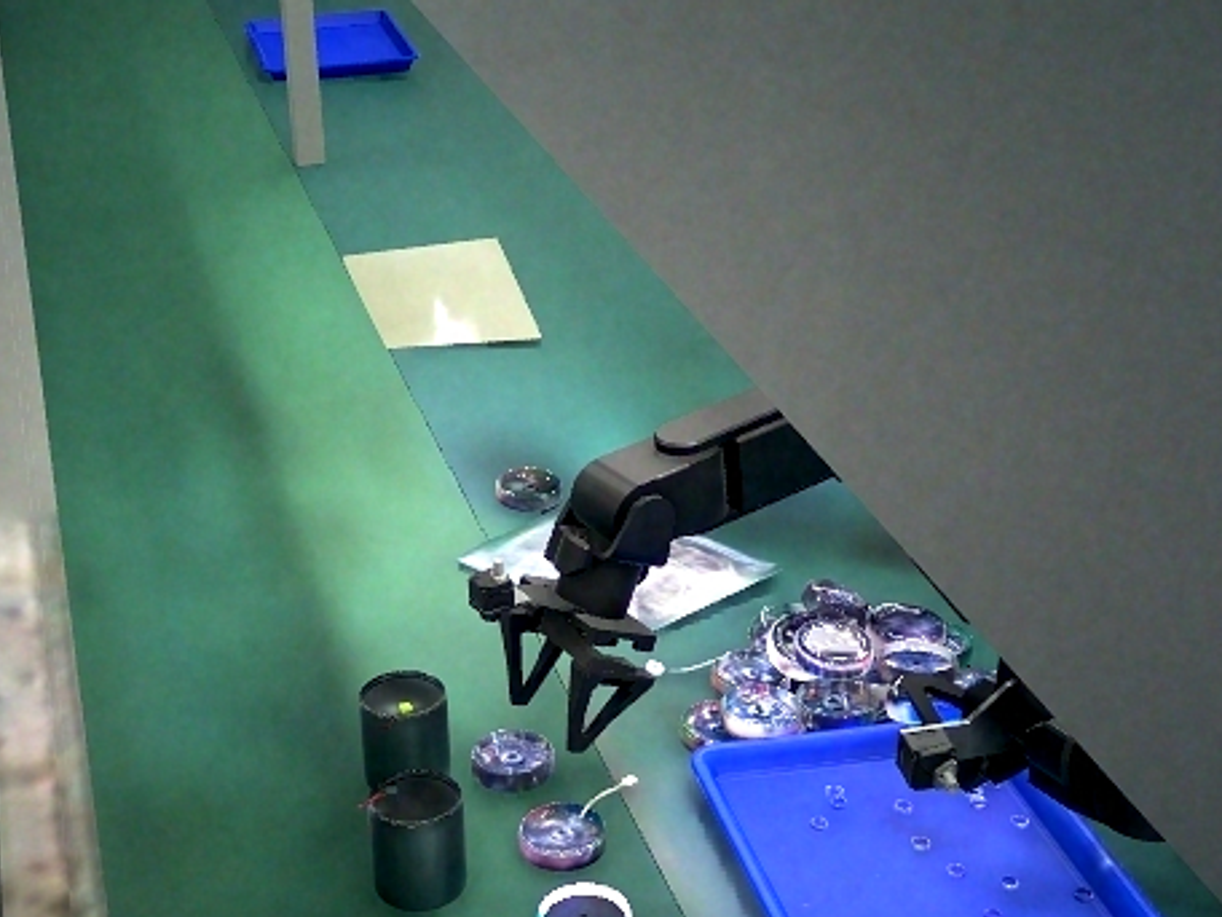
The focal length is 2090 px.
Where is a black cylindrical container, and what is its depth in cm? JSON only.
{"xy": [411, 859], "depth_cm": 143.7}
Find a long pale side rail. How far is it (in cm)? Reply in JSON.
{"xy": [52, 778], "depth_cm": 161.1}
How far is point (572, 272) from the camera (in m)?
2.602
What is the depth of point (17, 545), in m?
1.957
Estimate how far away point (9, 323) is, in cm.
246.1
